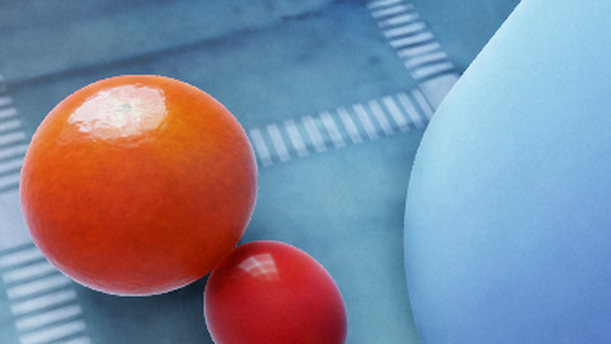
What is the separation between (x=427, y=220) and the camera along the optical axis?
0.149 m

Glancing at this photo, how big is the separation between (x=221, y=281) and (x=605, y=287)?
0.206 feet

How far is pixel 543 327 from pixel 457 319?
0.024m

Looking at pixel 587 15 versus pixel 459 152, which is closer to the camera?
pixel 587 15

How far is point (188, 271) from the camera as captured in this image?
12.7cm

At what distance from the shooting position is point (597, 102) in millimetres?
100

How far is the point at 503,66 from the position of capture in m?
0.132

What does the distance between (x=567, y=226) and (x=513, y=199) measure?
1.4 centimetres

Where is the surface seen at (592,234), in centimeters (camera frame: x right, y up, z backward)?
(3.9, -0.9, -10.1)

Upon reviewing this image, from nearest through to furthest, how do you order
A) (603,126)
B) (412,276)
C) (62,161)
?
1. (603,126)
2. (62,161)
3. (412,276)

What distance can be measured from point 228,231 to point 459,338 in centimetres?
4.7

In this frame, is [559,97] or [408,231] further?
[408,231]

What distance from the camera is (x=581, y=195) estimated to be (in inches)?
4.04

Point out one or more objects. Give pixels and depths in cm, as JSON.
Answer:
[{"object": "red cherry tomato", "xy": [307, 327], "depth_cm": 12.5}, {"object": "orange tangerine", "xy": [166, 187], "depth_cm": 12.0}]

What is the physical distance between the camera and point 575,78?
0.106m

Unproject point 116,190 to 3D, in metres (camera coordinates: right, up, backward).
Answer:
(-0.031, -0.003, -0.118)

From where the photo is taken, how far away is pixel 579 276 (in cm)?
10.4

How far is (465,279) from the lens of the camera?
13.2 centimetres
